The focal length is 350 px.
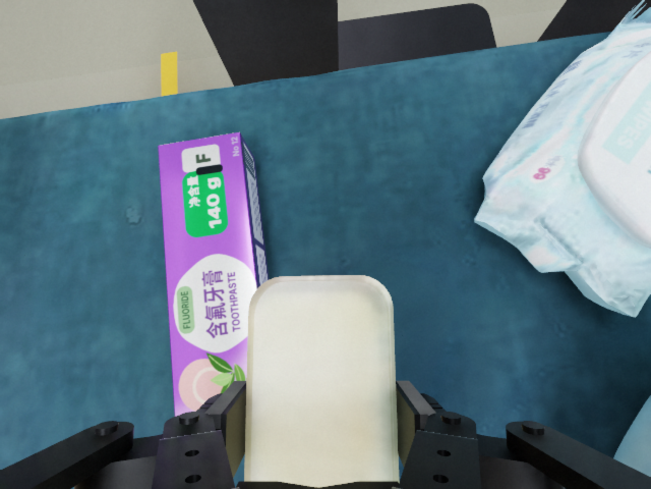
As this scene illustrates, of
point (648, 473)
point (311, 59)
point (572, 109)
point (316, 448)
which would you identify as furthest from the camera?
point (311, 59)

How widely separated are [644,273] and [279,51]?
39.9 centimetres

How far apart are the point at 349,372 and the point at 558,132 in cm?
20.2

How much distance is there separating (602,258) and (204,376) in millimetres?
235

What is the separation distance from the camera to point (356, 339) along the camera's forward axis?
0.406 ft

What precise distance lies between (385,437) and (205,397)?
4.51 inches

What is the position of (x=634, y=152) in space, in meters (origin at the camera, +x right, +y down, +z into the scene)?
(0.166, -0.050, 0.188)

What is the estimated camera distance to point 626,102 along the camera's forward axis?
19.4cm

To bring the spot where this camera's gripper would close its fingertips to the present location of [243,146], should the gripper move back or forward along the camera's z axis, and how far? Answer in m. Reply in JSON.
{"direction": "forward", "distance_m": 0.094}

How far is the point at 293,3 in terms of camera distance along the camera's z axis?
0.347m

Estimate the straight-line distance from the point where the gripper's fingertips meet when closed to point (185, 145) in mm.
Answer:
178

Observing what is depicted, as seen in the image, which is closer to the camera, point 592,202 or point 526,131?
point 592,202

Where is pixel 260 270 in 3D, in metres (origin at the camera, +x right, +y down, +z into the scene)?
(-0.041, 0.016, 0.219)

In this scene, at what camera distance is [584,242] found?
0.202m

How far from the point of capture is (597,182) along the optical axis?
7.39 inches

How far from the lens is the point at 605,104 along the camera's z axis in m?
0.198

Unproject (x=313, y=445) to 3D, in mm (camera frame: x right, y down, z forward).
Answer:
(-4, 69, 120)

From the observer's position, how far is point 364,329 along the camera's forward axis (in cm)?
12.4

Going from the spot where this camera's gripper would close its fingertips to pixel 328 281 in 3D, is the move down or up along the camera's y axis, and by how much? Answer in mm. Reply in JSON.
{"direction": "up", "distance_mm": 49}

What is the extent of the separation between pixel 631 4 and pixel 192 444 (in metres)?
0.628

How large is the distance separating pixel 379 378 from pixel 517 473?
49mm

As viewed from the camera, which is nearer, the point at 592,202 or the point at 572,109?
the point at 592,202

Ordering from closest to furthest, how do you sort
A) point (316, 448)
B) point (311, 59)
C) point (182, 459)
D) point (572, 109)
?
point (182, 459) < point (316, 448) < point (572, 109) < point (311, 59)

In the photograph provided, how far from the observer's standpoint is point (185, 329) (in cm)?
20.0

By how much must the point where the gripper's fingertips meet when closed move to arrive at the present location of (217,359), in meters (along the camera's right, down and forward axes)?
(-0.060, 0.002, 0.065)

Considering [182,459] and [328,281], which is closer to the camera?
[182,459]

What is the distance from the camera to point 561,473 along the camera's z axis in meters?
0.071
